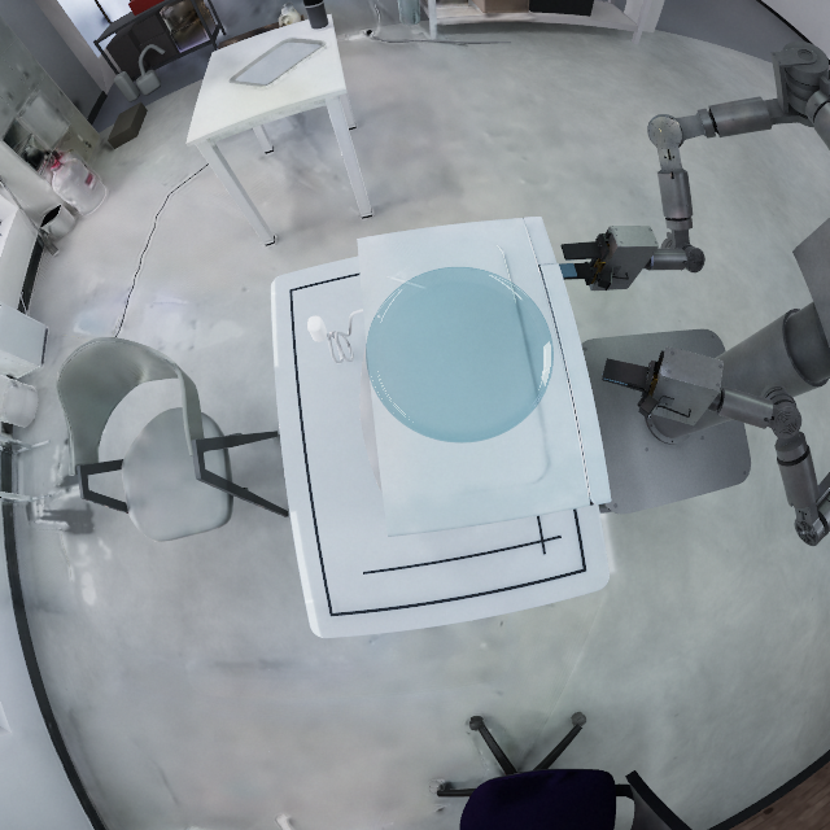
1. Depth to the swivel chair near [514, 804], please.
0.850 m, roughly.
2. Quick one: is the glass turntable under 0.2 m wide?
No.
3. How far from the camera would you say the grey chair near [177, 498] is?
Roughly 1.152 m from the viewpoint.
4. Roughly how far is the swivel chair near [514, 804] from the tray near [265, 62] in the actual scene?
About 2.818 m, straight-line.
